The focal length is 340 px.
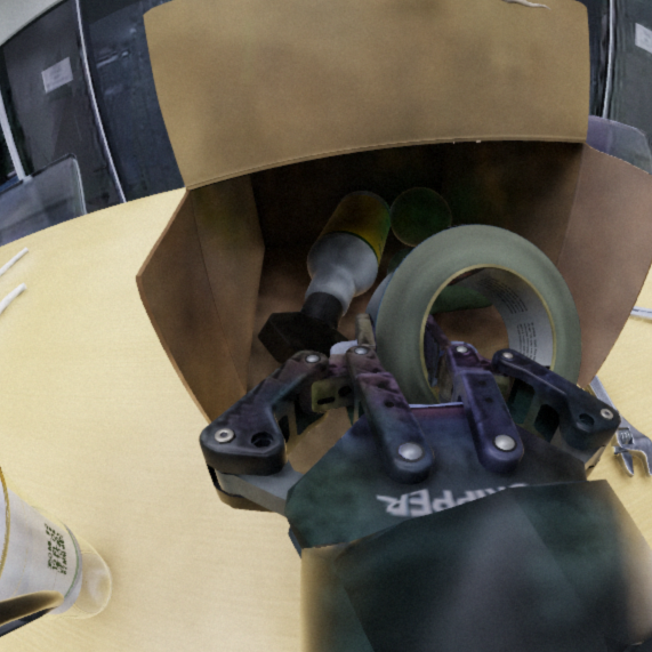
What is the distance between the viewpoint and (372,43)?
0.109m

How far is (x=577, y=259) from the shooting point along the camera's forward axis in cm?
18.1

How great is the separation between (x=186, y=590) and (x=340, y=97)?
27.7 centimetres

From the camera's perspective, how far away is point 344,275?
0.879 ft

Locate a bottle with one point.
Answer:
[348,275]

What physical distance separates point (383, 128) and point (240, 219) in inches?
7.14

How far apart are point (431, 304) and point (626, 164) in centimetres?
14.4

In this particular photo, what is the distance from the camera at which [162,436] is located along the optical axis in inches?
9.16

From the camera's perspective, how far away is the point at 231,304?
23.5 centimetres

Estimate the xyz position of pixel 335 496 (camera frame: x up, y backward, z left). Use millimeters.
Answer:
(-39, -71, -2)

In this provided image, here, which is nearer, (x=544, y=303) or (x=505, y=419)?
(x=505, y=419)

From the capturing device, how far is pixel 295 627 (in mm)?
132

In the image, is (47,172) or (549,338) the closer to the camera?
(549,338)

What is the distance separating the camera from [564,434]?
8.6 centimetres

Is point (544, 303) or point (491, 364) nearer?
point (491, 364)

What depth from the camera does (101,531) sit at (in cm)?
17.3

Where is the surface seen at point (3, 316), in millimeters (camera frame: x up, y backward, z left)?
(10, -407, 574)

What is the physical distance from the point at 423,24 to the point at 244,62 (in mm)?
81
